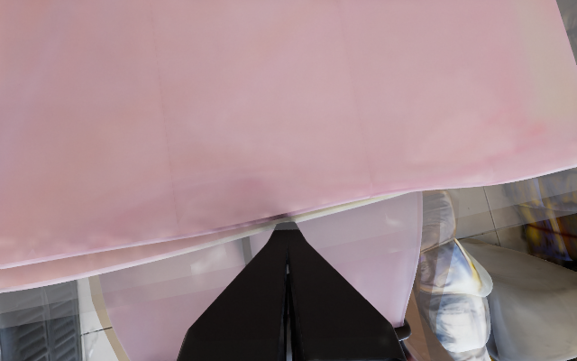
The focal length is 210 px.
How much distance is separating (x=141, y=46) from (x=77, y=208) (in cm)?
7.0

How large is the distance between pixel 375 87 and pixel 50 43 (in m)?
0.137

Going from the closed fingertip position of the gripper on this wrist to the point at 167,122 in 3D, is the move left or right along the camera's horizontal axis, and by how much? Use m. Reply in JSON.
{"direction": "left", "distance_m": 0.048}

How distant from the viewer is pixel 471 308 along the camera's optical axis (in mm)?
479

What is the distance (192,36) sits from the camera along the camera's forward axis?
91 mm

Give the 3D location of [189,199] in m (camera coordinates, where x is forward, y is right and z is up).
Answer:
(0.085, -0.039, -0.008)

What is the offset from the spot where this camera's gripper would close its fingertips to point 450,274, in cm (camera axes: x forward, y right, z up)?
(36.1, 36.2, -18.7)

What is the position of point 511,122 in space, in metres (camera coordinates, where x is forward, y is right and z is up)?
(0.098, 0.102, 0.026)

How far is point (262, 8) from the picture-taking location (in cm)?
9.3

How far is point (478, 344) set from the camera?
0.472m

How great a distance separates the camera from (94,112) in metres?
0.087

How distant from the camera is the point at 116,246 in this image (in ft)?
0.284

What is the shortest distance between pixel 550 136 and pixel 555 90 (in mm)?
23

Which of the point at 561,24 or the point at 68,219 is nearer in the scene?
the point at 68,219

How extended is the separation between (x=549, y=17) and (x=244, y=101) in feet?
0.503

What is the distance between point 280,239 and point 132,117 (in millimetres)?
77

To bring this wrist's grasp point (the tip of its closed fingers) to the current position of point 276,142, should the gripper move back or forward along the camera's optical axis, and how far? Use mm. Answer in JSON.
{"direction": "back", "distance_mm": 30}

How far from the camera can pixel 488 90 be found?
0.098 meters

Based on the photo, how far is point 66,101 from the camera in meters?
0.087

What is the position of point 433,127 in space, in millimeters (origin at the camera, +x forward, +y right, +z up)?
(94, 63, 23)

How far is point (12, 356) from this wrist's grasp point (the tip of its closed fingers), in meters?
1.266

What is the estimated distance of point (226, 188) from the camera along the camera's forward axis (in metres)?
0.086

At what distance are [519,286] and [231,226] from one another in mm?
991
